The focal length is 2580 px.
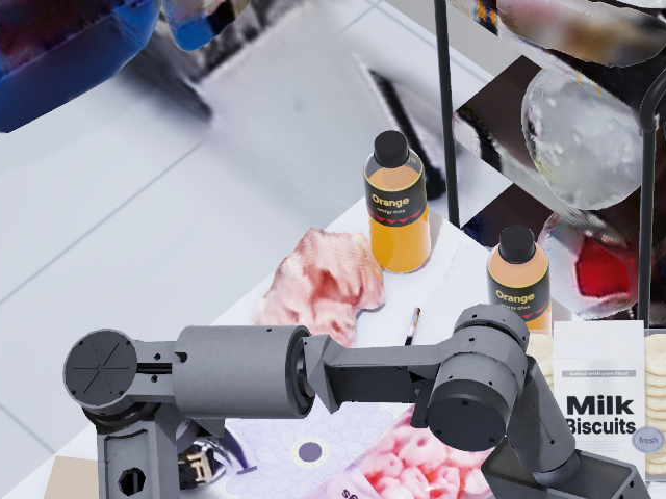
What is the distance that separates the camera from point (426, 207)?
2.413 metres

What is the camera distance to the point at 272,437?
2.362 metres

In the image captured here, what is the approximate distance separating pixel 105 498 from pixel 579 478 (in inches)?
14.46

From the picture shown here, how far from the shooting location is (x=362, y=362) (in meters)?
1.918

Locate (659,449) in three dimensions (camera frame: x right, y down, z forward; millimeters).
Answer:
(285, 175, 2259)

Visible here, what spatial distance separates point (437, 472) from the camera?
2.228 metres

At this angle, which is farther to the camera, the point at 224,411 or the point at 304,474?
the point at 304,474

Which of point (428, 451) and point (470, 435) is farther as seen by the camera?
point (428, 451)

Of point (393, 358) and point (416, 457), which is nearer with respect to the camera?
point (393, 358)

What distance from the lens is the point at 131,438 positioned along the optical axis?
6.656ft

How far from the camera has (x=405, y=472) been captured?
223.4 cm

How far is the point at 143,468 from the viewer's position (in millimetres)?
2016

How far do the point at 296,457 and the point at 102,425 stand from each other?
1.149 feet

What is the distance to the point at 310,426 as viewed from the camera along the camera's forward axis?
7.762ft

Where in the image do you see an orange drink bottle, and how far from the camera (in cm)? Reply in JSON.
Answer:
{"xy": [396, 216], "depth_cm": 238.6}

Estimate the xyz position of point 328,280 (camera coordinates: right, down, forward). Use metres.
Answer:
(-0.004, 0.029, 2.428)

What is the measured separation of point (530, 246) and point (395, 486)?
0.788 ft

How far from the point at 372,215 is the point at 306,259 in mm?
88
